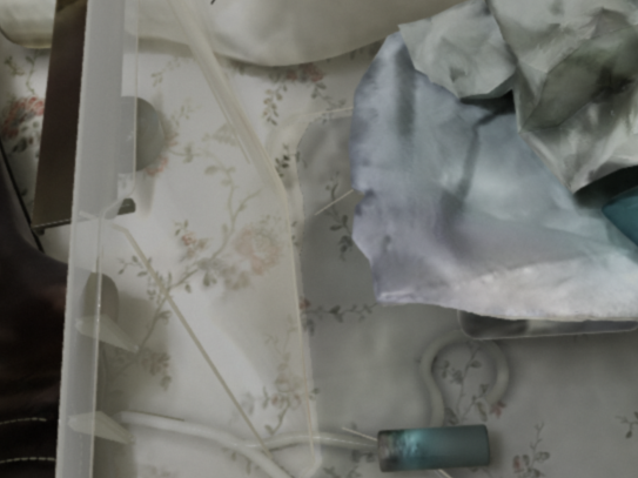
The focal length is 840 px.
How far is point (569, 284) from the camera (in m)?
0.381
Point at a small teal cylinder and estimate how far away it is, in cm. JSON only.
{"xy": [412, 442], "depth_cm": 45.3}
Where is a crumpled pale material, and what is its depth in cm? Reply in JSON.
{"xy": [550, 60], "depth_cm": 37.9}
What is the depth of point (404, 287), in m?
0.372
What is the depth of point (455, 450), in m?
0.450
